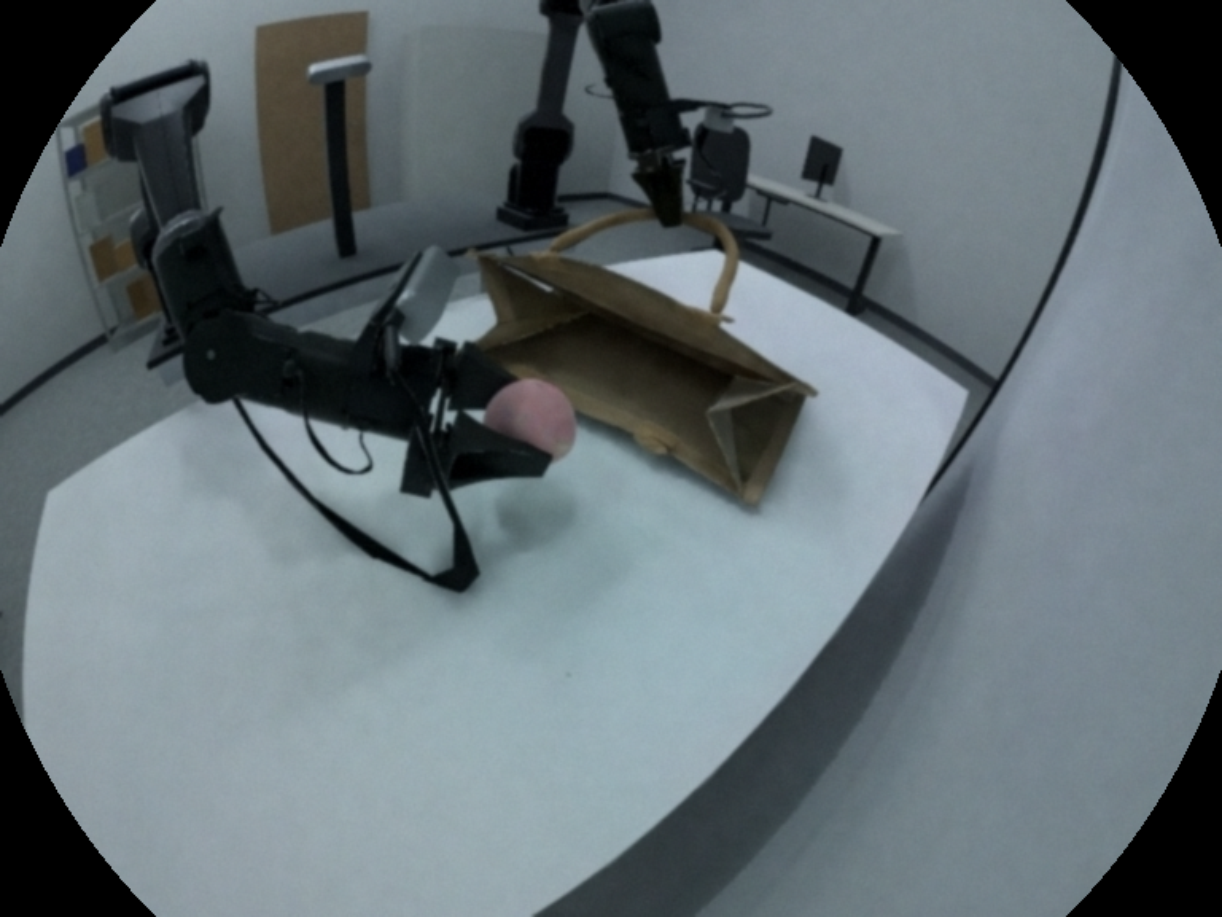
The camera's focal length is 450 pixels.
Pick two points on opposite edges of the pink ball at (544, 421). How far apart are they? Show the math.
Physical size ≈ 6.3 cm
Opposite edges: (498, 393), (575, 439)
Apparent size = sqrt((575 - 498)^2 + (439 - 393)^2) = 90 px
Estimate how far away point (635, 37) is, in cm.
28.7
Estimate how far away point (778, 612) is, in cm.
31.3
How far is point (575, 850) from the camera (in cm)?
18.2
